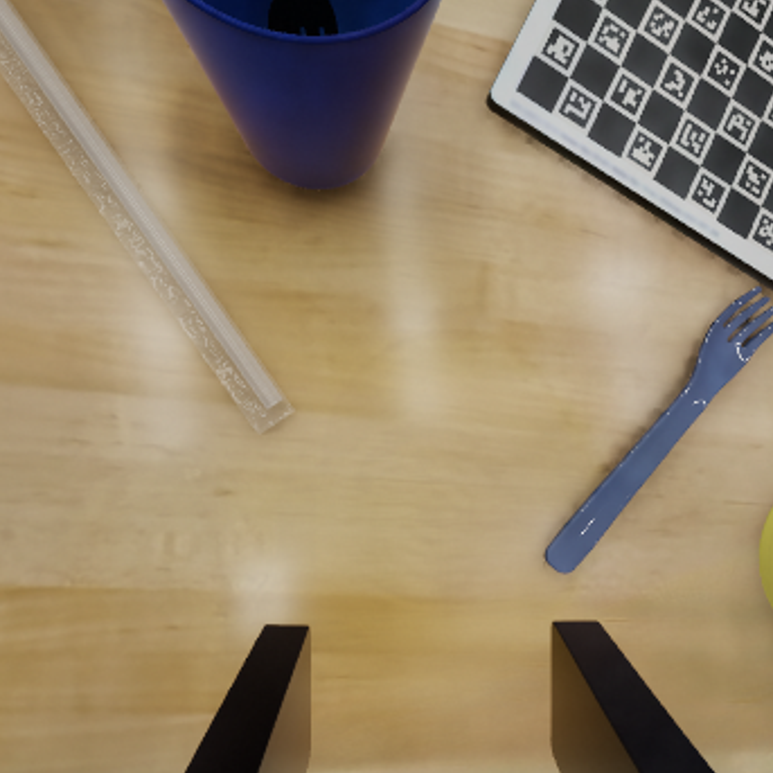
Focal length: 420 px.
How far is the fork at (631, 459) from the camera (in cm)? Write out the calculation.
Actual size ≈ 17.4 cm
Edges: (546, 561), (769, 297)
Size in pixels = √((769 − 546)² + (561 − 297)²) = 346 px
Depth = focal length × actual size ÷ size in pixels = 420 × 17.4 ÷ 346 = 21.1 cm
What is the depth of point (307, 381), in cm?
18.7
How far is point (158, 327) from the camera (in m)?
0.177
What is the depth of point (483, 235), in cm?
20.1
